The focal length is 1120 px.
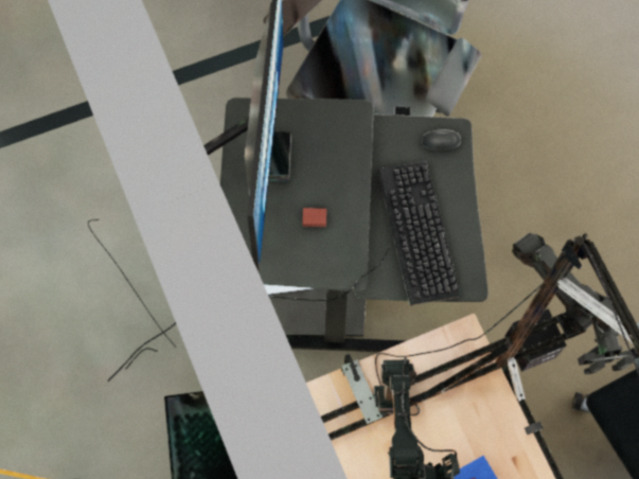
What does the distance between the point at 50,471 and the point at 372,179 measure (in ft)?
5.363

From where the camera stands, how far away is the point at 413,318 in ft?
13.918

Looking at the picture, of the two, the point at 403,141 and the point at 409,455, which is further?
the point at 403,141

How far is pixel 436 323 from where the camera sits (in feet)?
13.897

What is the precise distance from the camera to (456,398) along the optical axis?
3.293 metres

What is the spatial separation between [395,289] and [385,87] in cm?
91.0

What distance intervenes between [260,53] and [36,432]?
6.042 ft

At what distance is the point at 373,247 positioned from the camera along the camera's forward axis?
11.165 ft

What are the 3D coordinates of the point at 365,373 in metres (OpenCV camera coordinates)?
(0.135, 0.396, 3.316)

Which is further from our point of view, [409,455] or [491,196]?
[491,196]

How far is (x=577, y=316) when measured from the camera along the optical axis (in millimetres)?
3208

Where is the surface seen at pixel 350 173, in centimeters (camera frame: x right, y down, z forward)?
(9.2, -19.9, 337.6)

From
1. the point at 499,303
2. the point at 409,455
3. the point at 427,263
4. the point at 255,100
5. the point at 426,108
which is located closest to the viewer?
the point at 409,455

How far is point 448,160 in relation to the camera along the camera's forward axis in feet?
11.464

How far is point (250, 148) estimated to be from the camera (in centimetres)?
289.8

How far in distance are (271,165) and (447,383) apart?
817 millimetres

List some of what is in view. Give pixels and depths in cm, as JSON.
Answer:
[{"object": "keyboard", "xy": [410, 185], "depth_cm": 343.9}, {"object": "mouse", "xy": [439, 143], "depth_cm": 347.5}]

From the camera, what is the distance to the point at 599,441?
4.091 m
